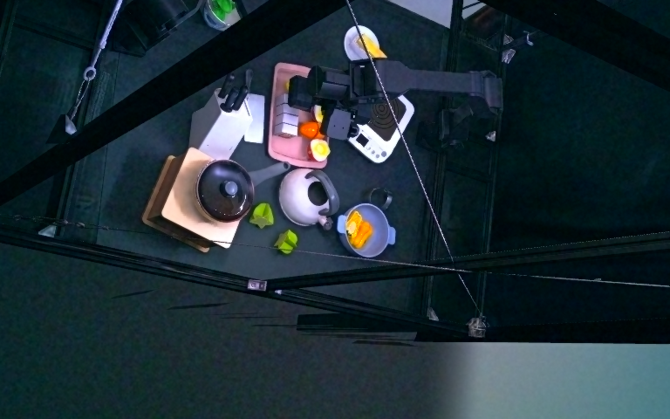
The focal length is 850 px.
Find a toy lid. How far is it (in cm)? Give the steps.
Position in the image: (229, 194)
Edges: (225, 159), (225, 222)
Apparent span = 222 − 159 = 63 px
True span ≈ 11.8 cm
Depth = focal length × true span / apparent span = 850 × 11.8 / 63 = 159.2 cm
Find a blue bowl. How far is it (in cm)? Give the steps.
Position in the image: (386, 231)
Edges: (349, 209), (380, 253)
Apparent span = √((380 − 349)² + (253 − 209)²) = 54 px
True span ≈ 12.4 cm
Depth = focal length × true span / apparent span = 850 × 12.4 / 54 = 195.2 cm
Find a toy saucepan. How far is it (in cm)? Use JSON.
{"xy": [258, 175], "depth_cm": 164.6}
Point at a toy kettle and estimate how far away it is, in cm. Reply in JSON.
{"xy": [298, 194], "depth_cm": 178.8}
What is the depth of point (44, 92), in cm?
158.8
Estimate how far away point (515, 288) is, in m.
2.01
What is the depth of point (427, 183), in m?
2.06
